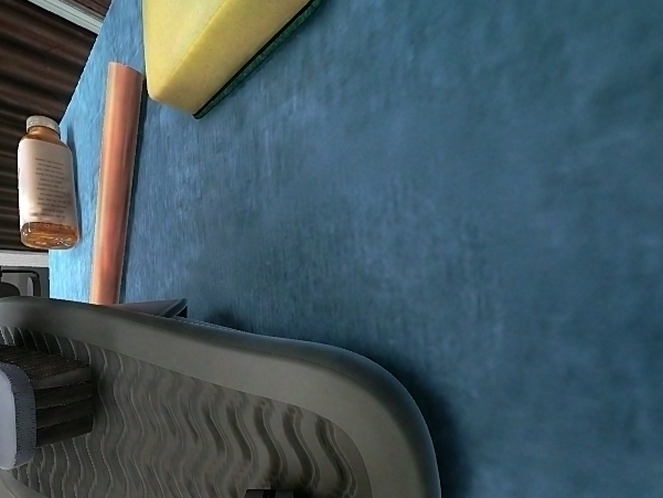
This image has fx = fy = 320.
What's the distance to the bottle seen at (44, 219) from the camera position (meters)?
0.409 meters.
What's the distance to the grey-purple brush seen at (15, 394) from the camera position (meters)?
0.112 meters.
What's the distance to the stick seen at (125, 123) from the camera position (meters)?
0.262 meters.
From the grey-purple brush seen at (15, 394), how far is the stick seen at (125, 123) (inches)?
9.2 inches.
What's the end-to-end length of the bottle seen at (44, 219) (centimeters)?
16.9 centimeters.
